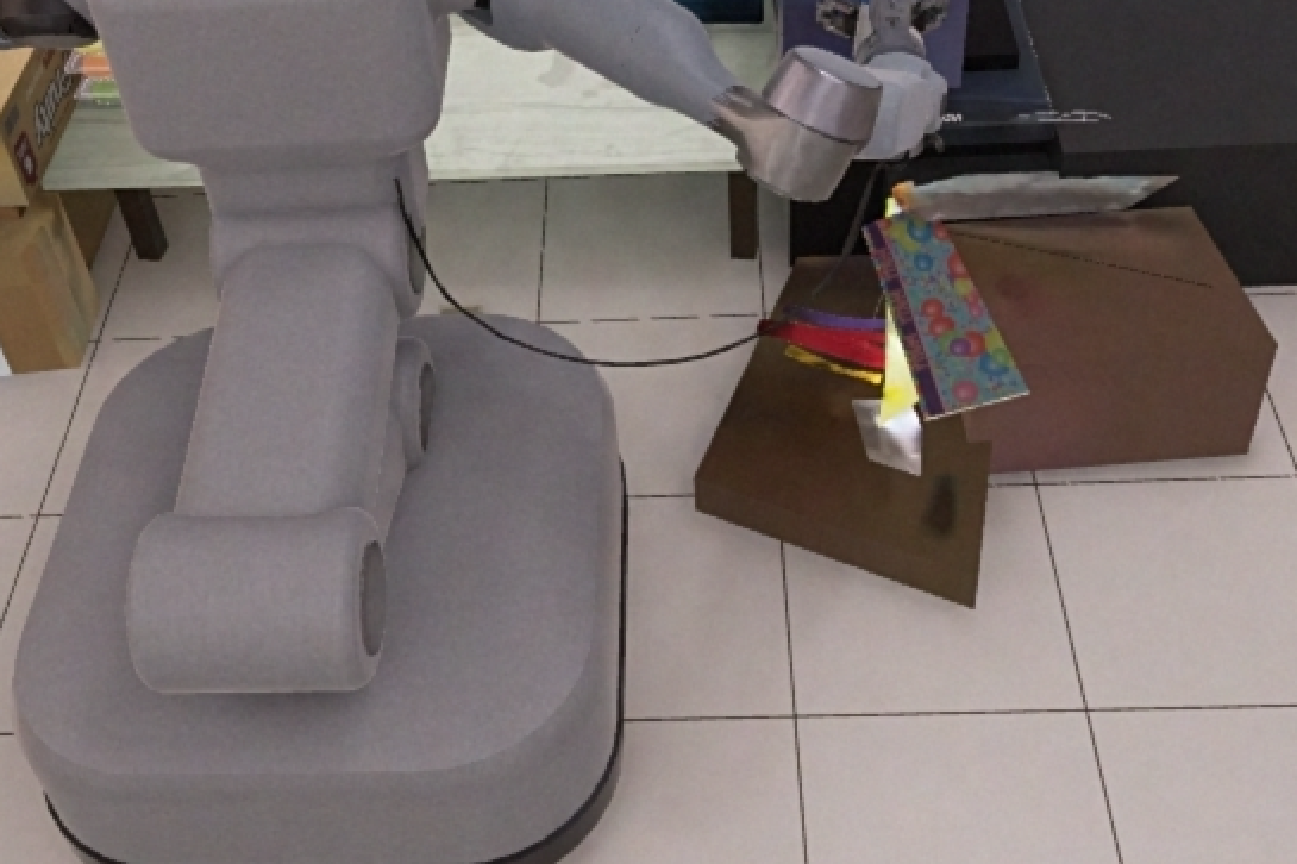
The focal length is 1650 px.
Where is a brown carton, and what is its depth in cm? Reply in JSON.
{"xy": [1110, 384], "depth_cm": 184.4}
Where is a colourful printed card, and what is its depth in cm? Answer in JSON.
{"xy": [960, 367], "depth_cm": 182.3}
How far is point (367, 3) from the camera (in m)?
1.437
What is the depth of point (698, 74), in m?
1.383
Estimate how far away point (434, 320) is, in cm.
185.4
